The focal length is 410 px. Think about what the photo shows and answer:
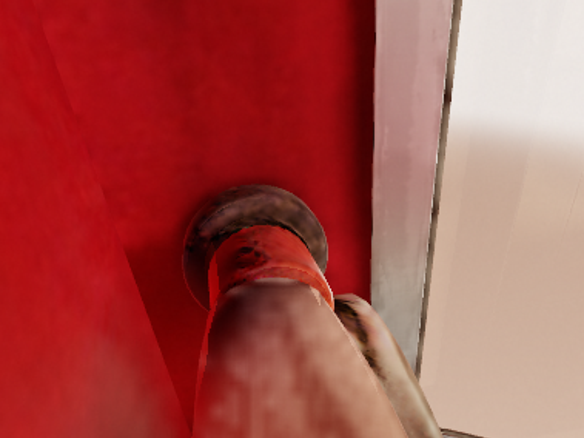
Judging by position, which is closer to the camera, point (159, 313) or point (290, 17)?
point (290, 17)

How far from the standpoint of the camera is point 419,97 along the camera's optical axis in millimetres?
220

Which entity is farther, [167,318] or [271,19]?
[167,318]

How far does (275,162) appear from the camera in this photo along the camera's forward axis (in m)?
0.271

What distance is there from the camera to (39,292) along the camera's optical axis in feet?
0.564

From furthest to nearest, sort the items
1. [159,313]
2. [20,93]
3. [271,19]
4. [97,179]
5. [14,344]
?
1. [159,313]
2. [97,179]
3. [271,19]
4. [20,93]
5. [14,344]

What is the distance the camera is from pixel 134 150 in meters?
0.251

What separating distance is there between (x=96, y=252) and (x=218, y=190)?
0.277ft

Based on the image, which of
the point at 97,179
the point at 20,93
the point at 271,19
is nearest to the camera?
the point at 20,93

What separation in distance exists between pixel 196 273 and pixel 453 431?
0.884ft

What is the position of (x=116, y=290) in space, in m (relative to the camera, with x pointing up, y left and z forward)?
(-0.046, 0.114, 0.263)

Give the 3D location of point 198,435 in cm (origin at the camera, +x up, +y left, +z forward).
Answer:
(-8.8, 3.9, 17.0)

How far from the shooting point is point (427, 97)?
21.9 centimetres

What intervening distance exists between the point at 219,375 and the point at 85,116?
6.56 inches

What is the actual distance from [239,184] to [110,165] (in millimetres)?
83

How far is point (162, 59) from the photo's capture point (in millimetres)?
226

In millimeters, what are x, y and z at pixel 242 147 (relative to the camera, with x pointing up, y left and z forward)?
(47, 32, 262)

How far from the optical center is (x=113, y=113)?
0.778 feet

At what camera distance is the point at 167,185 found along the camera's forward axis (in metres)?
0.267

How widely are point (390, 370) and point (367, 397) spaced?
0.027 m

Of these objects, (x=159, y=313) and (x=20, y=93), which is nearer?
(x=20, y=93)

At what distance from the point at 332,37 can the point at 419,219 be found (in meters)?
0.122

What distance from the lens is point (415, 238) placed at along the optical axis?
26.8cm
